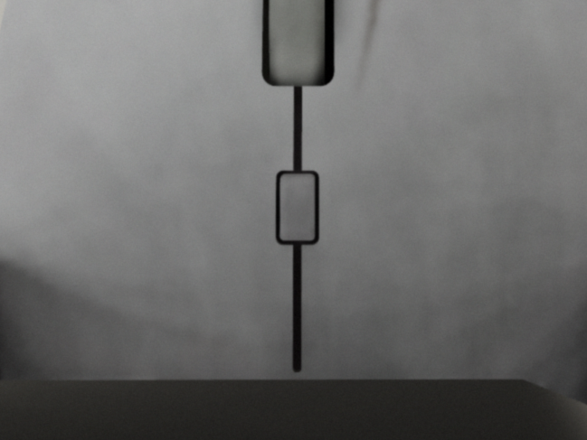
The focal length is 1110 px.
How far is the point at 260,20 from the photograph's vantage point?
0.099 metres

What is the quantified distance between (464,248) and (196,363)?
2.5cm

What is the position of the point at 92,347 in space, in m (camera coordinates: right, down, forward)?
(-0.018, 0.011, 0.098)

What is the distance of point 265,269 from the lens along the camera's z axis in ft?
0.311

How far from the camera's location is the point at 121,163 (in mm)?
99

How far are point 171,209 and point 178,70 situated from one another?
0.042 ft

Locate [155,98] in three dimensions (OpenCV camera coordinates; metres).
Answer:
(-0.012, -0.011, 0.099)

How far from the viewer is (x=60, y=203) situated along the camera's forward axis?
10.0cm

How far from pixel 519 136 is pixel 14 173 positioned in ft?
0.151

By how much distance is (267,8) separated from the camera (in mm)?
118

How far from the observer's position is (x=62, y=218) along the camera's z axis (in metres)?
0.100

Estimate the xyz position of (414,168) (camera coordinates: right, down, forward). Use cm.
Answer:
(1.1, -0.5, 9.7)

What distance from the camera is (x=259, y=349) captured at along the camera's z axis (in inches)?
3.71

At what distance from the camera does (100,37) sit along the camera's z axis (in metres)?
0.102

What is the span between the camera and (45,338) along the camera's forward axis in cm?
10.0
